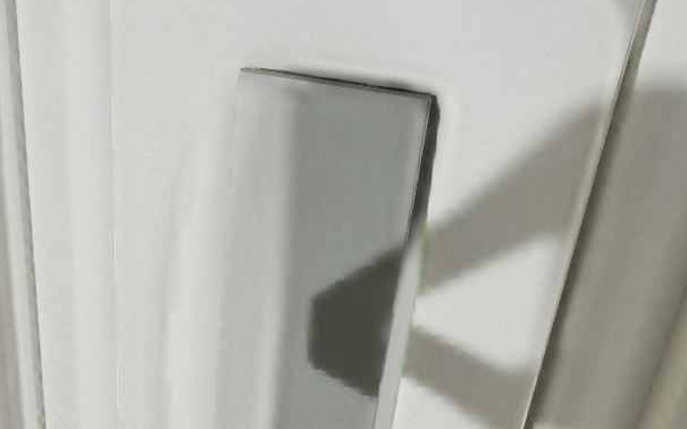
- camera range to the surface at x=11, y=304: 6 inches
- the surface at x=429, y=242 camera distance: 5 inches
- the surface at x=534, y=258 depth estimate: 5 inches
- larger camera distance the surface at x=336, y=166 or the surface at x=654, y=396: the surface at x=654, y=396
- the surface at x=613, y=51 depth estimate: 5 inches
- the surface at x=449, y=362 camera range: 6 inches
